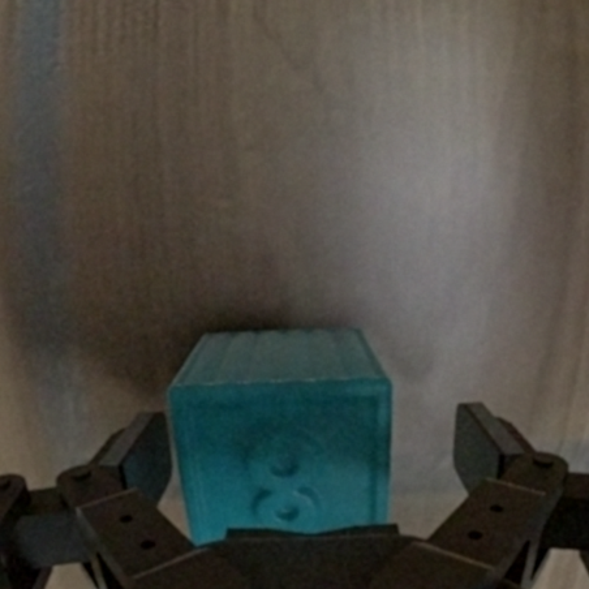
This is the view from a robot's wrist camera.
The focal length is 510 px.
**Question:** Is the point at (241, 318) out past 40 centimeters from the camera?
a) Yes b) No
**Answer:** b

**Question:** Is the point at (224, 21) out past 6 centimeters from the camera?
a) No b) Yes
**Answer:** b

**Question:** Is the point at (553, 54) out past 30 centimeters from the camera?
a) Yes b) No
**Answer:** b

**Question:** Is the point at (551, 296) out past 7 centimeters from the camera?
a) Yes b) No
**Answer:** a

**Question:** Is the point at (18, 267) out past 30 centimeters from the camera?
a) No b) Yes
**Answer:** a

